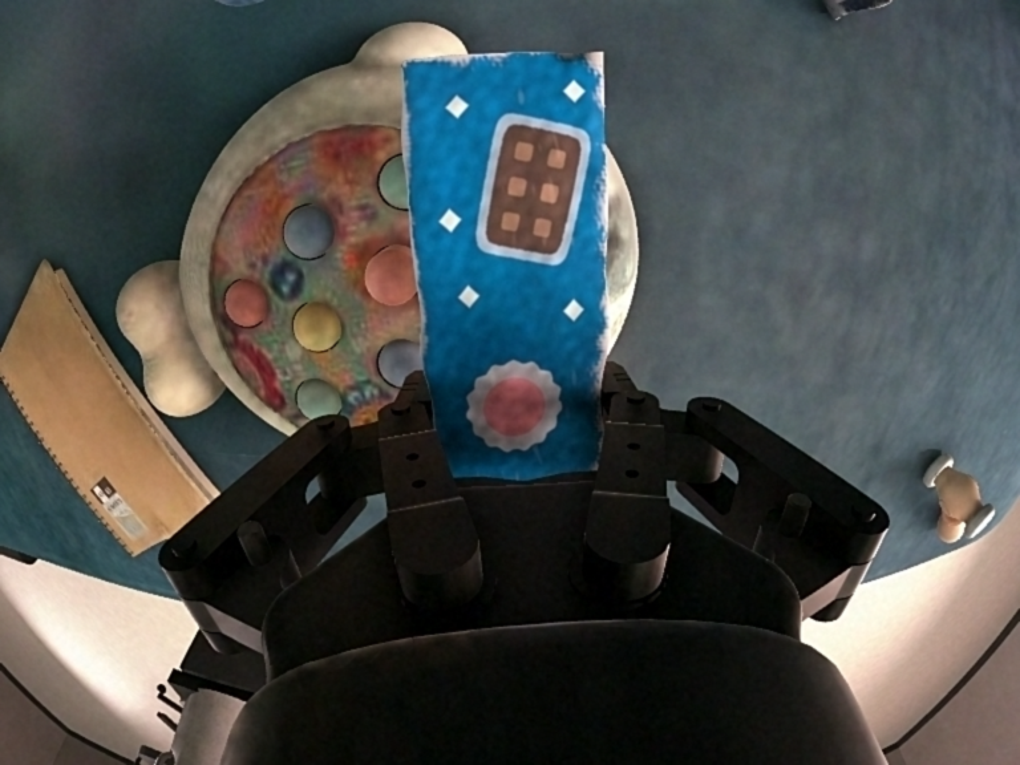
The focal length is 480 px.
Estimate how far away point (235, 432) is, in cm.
27.0
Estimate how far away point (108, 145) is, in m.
0.189
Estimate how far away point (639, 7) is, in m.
0.175
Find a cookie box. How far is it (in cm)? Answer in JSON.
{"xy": [488, 308], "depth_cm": 10.5}
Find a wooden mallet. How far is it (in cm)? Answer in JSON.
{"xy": [963, 497], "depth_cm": 24.9}
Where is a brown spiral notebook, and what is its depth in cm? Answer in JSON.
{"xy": [110, 433], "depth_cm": 25.8}
